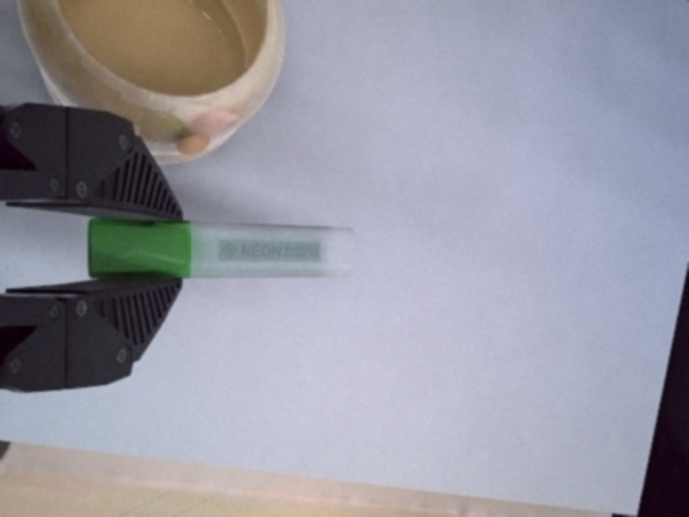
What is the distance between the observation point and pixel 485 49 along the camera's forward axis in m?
0.382

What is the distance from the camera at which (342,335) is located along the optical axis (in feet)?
1.100

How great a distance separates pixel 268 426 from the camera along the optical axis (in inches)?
12.38

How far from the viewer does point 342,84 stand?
0.331 metres

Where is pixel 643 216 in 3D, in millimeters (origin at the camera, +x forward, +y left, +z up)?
(466, -283, 40)

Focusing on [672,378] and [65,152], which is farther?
[672,378]

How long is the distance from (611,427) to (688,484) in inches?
39.04

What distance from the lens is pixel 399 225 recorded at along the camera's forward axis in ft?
1.156

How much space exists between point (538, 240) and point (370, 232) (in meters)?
0.158

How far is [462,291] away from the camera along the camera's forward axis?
0.377 meters

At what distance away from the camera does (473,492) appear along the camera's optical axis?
0.386m

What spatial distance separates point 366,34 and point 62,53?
0.693 feet

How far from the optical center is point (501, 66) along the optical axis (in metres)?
0.389

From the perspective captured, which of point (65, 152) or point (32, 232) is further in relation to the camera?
point (32, 232)

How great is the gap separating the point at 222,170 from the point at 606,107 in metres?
0.349

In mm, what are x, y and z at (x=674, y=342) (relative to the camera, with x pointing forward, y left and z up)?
(1337, -895, -228)

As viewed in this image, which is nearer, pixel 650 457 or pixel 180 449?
pixel 180 449
